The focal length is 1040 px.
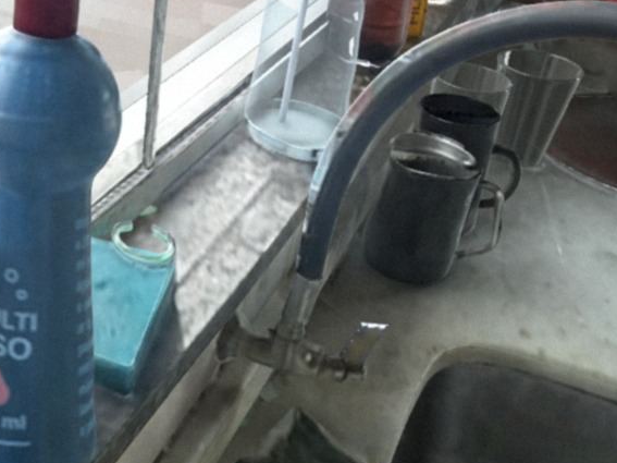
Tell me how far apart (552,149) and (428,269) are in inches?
15.86

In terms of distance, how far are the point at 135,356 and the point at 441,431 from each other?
48.3 cm

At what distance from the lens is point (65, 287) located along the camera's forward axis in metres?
0.448

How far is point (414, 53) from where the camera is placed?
0.602 m

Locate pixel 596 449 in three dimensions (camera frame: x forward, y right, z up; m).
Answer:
(0.945, 0.252, -0.191)

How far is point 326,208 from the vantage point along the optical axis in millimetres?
697

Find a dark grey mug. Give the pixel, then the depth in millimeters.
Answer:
(431, 228), 978 millimeters

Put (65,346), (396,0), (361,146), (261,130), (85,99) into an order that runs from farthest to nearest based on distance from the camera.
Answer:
(396,0) → (261,130) → (361,146) → (65,346) → (85,99)

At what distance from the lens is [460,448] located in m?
0.987

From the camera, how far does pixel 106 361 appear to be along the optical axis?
21.74 inches

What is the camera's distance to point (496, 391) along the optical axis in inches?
37.69

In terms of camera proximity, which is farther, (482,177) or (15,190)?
(482,177)

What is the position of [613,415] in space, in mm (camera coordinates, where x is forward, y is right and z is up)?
(928, 261, -158)

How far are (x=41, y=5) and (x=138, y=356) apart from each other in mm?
229

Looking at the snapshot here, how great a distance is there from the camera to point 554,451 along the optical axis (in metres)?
0.960

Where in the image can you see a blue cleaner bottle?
(28,382)

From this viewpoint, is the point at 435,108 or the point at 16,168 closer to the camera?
the point at 16,168

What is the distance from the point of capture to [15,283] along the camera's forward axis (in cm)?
43.8

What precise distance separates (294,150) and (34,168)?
44.9 cm
